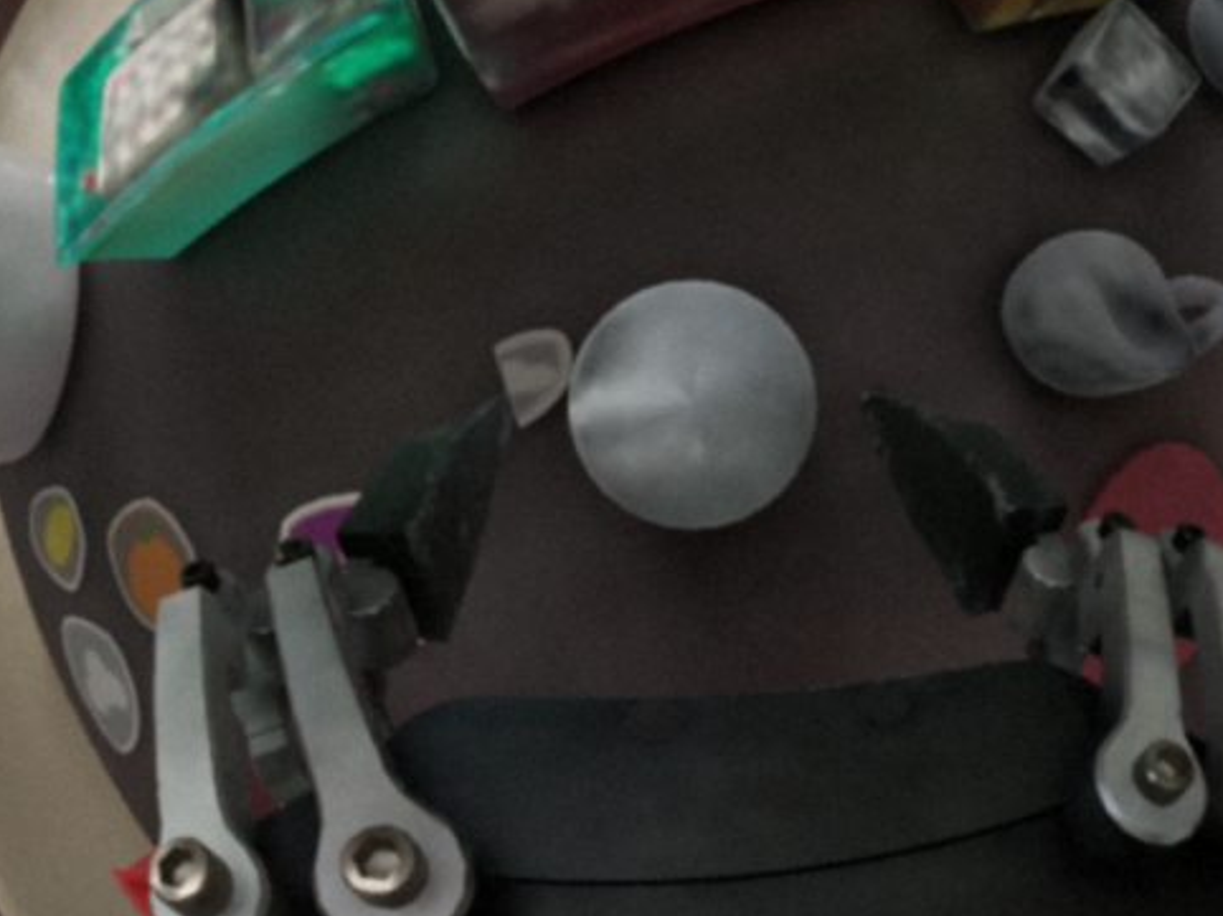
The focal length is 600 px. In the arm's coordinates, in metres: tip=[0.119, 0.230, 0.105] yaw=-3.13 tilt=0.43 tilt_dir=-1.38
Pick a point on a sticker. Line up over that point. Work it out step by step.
Sticker: pixel (59, 518)
Where the gripper would land: (690, 396)
Error right in the picture ≈ -0.297 m
Error up in the picture ≈ -0.043 m
Picture right, in the arm's axes = (cos(yaw), sin(yaw)) = (cos(-3.13), sin(-3.13)) = (-1.000, -0.012)
Picture up, in the arm's axes = (-sin(yaw), cos(yaw)) = (0.012, -1.000)
Move = error right × picture right + error up × picture up = -0.297 × (-1.000, -0.012) + (-0.043) × (0.012, -1.000) = (0.296, 0.047) m
New position = tip + move = (0.119, 0.230) + (0.296, 0.047) = (0.415, 0.277) m
Distance to move = √(0.296² + 0.047²) = 0.300 m
Lined up before the move (within 0.02 m)? 0.300 ≥ 0.02, so no
